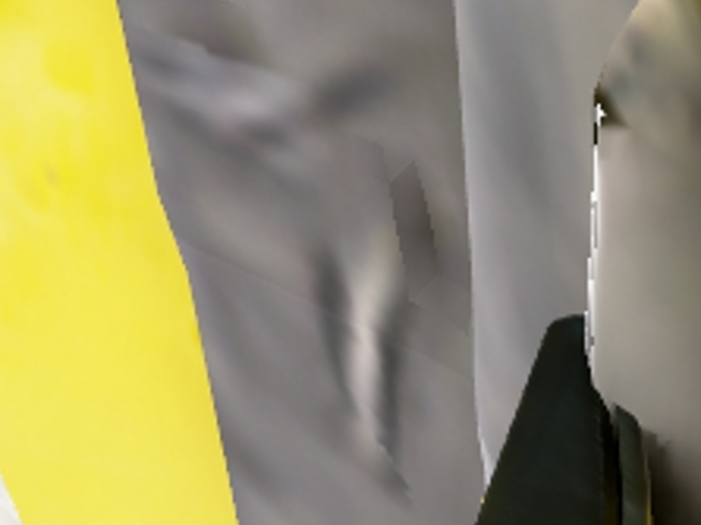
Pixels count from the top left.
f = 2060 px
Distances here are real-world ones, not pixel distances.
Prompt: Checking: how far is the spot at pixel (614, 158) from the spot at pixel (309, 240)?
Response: 79 mm

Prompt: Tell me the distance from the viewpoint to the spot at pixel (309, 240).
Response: 171 mm

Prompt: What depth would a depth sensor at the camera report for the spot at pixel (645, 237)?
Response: 91 mm

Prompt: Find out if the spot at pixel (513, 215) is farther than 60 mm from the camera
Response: yes

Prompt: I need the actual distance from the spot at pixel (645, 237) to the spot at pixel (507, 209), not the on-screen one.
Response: 43 mm

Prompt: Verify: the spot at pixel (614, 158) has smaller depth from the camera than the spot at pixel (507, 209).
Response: yes

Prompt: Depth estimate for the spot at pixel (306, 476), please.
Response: 187 mm

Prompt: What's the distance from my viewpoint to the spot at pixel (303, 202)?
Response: 169 mm

